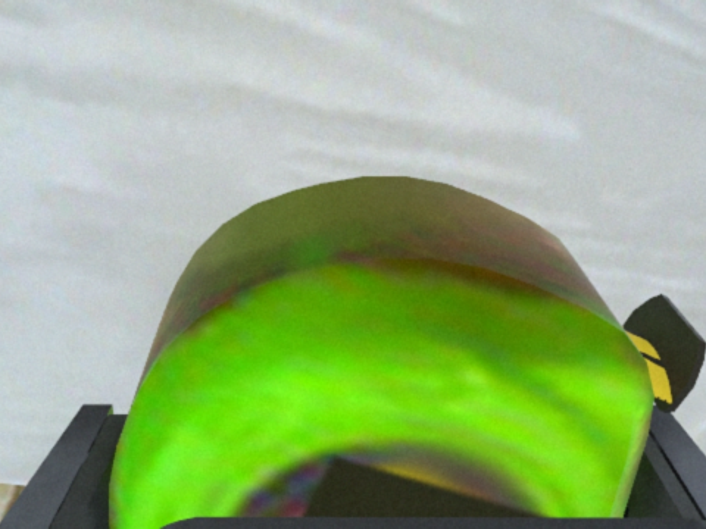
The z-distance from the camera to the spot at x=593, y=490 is 93 millimetres.
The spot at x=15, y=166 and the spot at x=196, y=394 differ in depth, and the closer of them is the spot at x=196, y=394.
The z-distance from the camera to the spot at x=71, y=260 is 146 millimetres.
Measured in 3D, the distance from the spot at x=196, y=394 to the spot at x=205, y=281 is 15 millimetres.
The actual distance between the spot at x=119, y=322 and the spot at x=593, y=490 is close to 96 millimetres.
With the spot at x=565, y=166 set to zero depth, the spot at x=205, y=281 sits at -74 millimetres.
